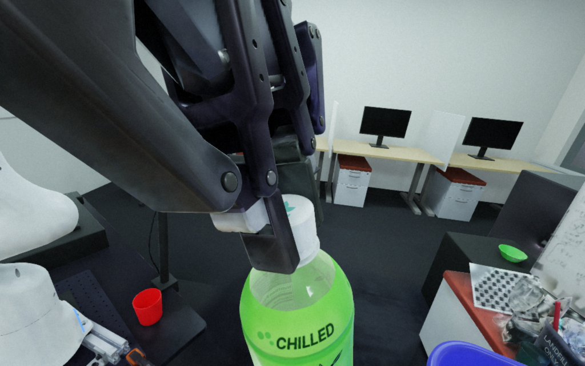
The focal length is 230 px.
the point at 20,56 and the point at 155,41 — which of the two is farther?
the point at 155,41

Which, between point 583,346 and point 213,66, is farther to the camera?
point 583,346

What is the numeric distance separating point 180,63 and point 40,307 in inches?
27.29

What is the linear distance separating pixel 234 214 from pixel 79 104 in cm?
4.6

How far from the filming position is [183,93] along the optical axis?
0.077 meters

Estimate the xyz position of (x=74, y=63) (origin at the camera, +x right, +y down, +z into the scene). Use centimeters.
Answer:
(-3.1, -1.7, 3.3)

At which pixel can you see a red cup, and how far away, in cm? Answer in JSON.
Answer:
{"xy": [145, 309], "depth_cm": 64.1}

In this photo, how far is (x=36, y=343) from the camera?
18.60 inches

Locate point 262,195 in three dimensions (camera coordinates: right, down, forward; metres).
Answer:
(-0.010, 0.004, 0.074)

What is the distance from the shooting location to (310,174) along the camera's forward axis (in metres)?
0.111

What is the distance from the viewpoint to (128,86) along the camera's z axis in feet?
0.126

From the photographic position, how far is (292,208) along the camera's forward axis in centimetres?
10.6

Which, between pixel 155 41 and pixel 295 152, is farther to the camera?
pixel 295 152

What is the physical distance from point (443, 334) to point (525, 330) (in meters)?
0.410

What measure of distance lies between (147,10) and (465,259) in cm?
176.8

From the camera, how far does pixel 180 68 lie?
0.064 metres

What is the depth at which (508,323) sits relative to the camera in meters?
0.931

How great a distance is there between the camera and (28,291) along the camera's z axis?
0.443 m
